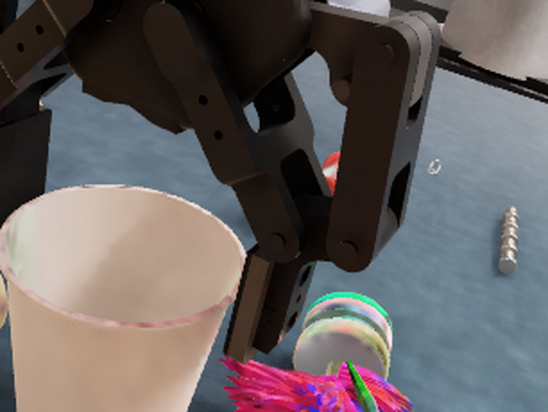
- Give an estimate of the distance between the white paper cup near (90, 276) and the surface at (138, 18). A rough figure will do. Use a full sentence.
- Measured in 3D, the distance from the white paper cup near (90, 276) to the surface at (138, 18) is 12 cm.
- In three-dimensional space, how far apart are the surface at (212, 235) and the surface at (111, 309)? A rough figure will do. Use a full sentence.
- The real-world distance between the surface at (212, 235) and the surface at (111, 309) is approximately 5 cm.
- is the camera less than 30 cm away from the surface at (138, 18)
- Yes
